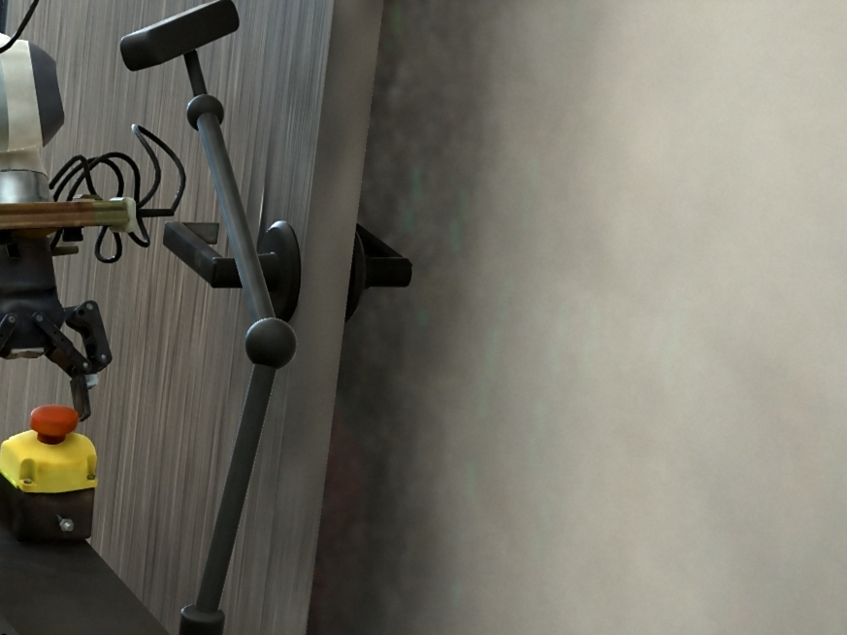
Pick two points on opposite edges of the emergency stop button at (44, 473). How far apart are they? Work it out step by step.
Actual span ≈ 11.4 cm
Endpoints: (44, 405), (44, 540)
Span in the image = 540 - 405 = 135 px
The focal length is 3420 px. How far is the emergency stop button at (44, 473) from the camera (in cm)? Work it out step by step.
Depth = focal length · actual span / span in the image = 3420 · 11.4 / 135 = 288.8 cm
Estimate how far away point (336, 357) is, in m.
2.98
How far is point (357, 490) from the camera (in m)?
3.29
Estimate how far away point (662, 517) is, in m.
2.80
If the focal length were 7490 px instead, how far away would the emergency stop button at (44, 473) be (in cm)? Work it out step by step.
Depth = focal length · actual span / span in the image = 7490 · 11.4 / 135 = 632.5 cm
